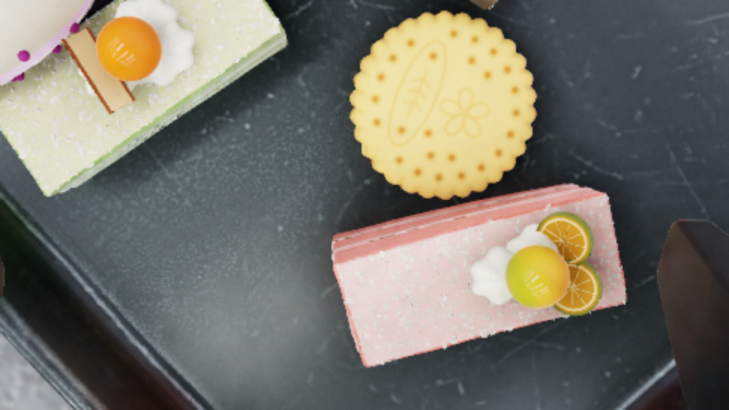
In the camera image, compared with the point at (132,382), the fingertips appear higher.
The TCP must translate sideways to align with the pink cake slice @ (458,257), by 3 centimeters right.
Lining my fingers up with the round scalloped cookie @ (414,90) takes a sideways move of 2 centimeters right.
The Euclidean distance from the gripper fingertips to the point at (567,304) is 10 centimeters.
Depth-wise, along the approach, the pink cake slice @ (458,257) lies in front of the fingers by 6 centimeters.
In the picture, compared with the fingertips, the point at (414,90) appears higher.
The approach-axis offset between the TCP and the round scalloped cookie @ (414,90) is 10 centimeters.
